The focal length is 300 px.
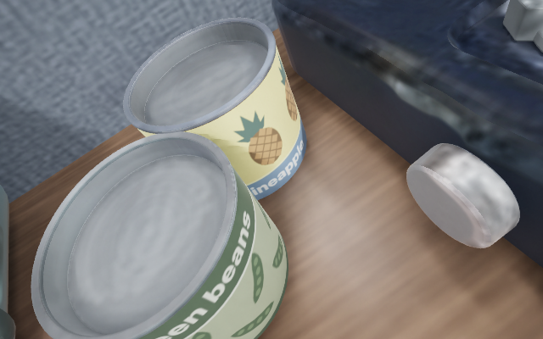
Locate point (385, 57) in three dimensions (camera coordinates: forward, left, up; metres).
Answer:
(0.100, -0.038, 0.037)

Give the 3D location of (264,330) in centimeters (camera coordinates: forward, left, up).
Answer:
(10.5, 0.3, -5.6)

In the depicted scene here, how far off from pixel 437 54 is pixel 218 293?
0.09m

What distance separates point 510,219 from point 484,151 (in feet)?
0.06

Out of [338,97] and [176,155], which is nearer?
[176,155]

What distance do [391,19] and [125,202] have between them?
4.38 inches

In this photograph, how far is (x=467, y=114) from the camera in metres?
0.08

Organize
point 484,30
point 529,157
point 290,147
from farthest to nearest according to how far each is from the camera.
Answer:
point 290,147, point 484,30, point 529,157

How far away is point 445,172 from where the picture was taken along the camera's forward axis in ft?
0.25

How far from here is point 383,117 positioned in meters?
0.12

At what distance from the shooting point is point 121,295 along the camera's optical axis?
8.1cm

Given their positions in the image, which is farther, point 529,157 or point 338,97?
point 338,97

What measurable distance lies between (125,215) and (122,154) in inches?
0.82

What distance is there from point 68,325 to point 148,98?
8.9 centimetres

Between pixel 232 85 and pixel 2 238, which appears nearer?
pixel 232 85

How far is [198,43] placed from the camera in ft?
0.46

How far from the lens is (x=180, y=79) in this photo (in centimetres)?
13.2

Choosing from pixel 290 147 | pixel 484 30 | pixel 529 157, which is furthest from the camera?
pixel 290 147

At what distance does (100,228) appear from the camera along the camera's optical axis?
0.10 meters

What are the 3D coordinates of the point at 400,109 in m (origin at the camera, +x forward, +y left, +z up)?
(0.103, -0.044, 0.020)

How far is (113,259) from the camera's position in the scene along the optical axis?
0.292 ft

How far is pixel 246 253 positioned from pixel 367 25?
0.293 feet

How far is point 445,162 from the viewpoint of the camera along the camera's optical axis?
0.08 metres
